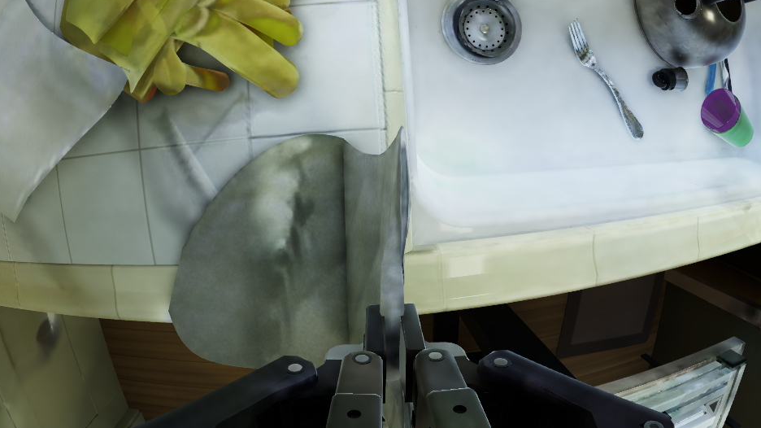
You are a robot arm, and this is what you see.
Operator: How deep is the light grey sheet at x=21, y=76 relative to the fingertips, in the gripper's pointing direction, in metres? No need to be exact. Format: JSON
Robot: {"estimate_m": 0.14}
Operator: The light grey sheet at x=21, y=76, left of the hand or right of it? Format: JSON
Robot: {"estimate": "left"}
